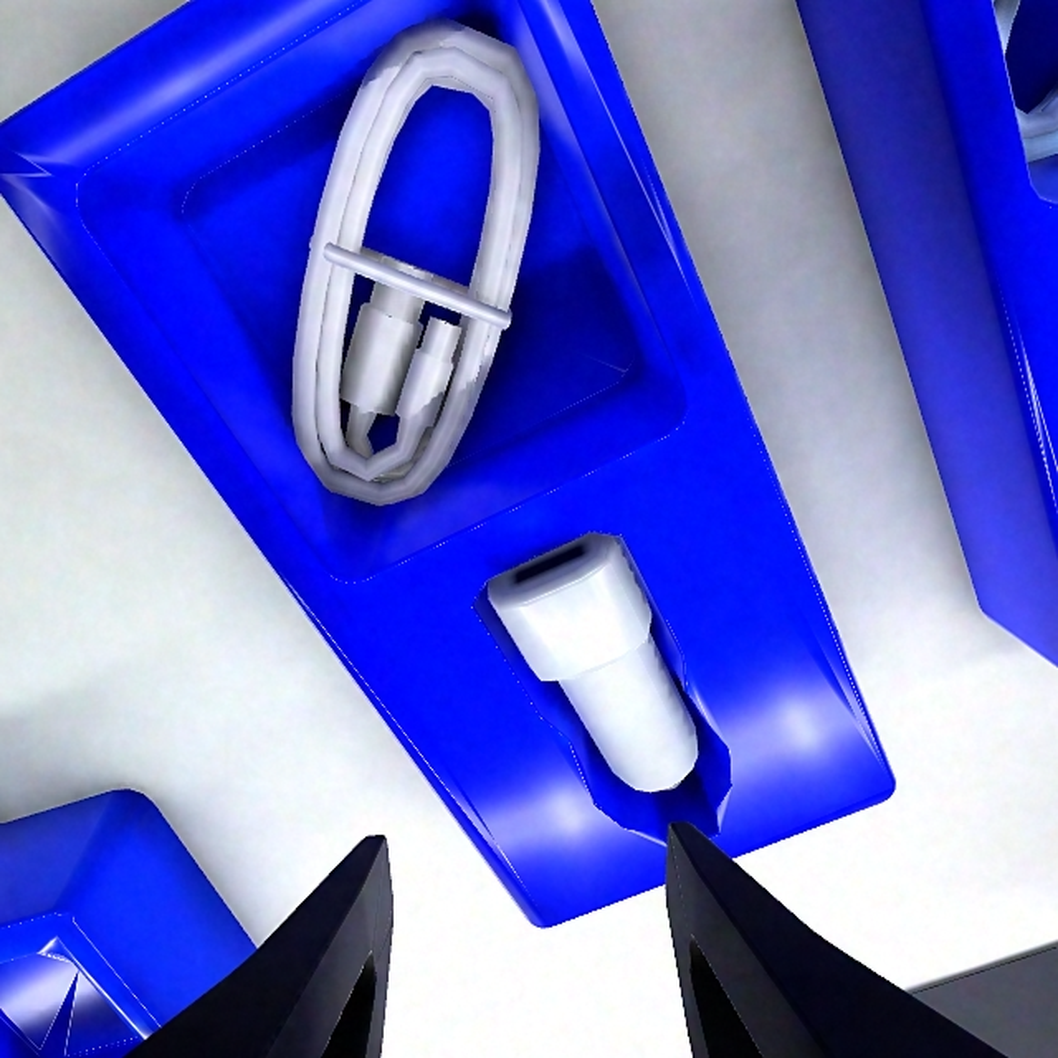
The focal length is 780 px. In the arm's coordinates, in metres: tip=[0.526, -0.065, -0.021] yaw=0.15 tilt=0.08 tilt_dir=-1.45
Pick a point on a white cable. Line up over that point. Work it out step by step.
White cable: at (440, 367)
Going straight down, the gripper lands at: (523, 731)
Offset right in the picture ≈ -0.012 m
Offset up in the picture ≈ 0.060 m
Picture right, in the arm's axes = (cos(yaw), sin(yaw)) = (cos(0.15), sin(0.15)) = (0.989, 0.149)
Picture up, in the arm's axes = (-sin(yaw), cos(yaw)) = (-0.149, 0.989)
Move = offset right × picture right + offset up × picture up = -0.012 × (0.989, 0.149) + 0.060 × (-0.149, 0.989) = (-0.021, 0.058) m
New position = tip + move = (0.526, -0.065) + (-0.021, 0.058) = (0.505, -0.007) m
Distance to move = √((-0.021)² + 0.058²) = 0.062 m
Lined up before the move (within 0.02 m)? 0.062 ≥ 0.02, so no
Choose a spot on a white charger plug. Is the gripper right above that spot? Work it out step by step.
White charger plug: at (645, 738)
Going straight down, the gripper lands at: (523, 731)
Offset right in the picture ≈ 0.021 m
Offset up in the picture ≈ -0.002 m
Picture right, in the arm's axes = (cos(yaw), sin(yaw)) = (cos(0.15), sin(0.15)) = (0.989, 0.149)
Picture up, in the arm's axes = (-sin(yaw), cos(yaw)) = (-0.149, 0.989)
Move = offset right × picture right + offset up × picture up = 0.021 × (0.989, 0.149) + (-0.002) × (-0.149, 0.989) = (0.021, 0.001) m
New position = tip + move = (0.526, -0.065) + (0.021, 0.001) = (0.547, -0.064) m
Distance to move = √(0.021² + 0.001²) = 0.021 m
Lined up (within 0.02 m)? 0.021 ≥ 0.02, so no
